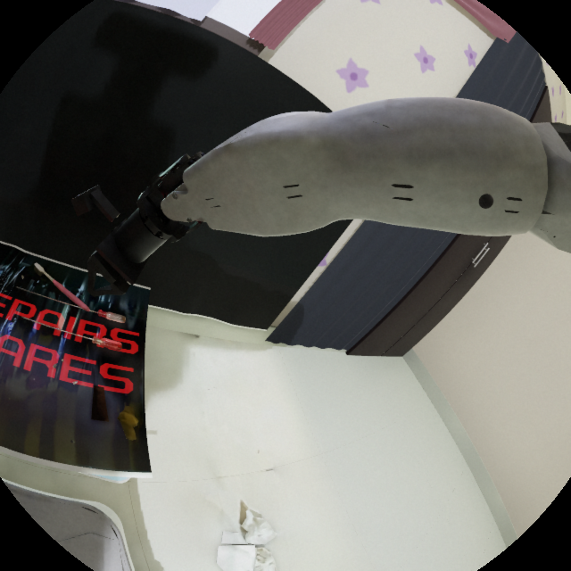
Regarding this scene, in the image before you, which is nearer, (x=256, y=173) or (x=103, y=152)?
(x=256, y=173)

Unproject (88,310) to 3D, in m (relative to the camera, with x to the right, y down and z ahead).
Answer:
(-0.357, 0.046, 0.325)

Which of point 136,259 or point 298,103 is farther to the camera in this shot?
point 298,103

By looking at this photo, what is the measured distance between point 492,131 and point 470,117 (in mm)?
16

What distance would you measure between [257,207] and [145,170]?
0.383m

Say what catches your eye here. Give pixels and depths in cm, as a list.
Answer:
- crumpled white tissue (260, 531): 33.8 cm

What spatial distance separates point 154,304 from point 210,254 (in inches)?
9.35

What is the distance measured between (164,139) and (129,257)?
284 mm

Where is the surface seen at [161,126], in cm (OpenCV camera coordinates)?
(-24.3, -31.1, 34.4)

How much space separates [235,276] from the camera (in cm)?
66.4

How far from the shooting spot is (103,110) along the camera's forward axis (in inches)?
10.68

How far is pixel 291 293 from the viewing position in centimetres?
77.6

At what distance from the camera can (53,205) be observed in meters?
0.331

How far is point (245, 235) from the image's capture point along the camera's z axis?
591 mm

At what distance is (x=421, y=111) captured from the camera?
9.7 cm

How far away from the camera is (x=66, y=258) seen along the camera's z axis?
426 mm

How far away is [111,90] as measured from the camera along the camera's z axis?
25.3 centimetres

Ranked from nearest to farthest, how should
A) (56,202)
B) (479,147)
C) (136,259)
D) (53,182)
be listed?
(479,147)
(136,259)
(53,182)
(56,202)
